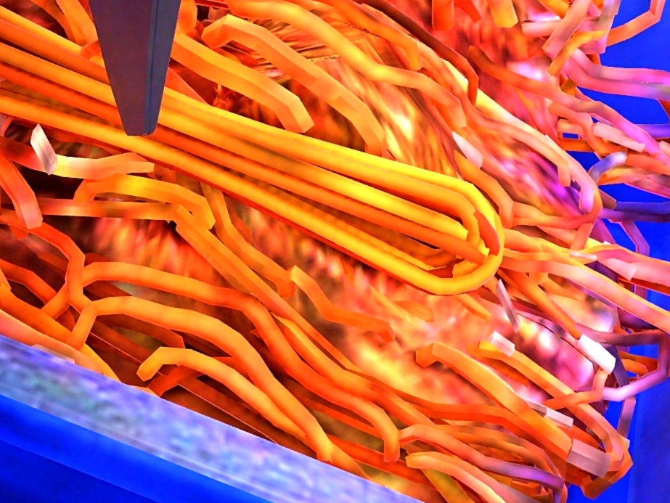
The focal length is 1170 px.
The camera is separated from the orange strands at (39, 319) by 32.8 centimeters.
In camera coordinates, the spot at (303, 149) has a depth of 33.4 centimeters.
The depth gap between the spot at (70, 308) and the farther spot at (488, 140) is 6.1 centimeters.
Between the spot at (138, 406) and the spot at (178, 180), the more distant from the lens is the spot at (178, 180).
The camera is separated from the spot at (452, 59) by 36.8 centimeters.
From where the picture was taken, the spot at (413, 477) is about 36.4 centimeters away.
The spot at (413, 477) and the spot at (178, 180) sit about 11.7 centimeters from each other.
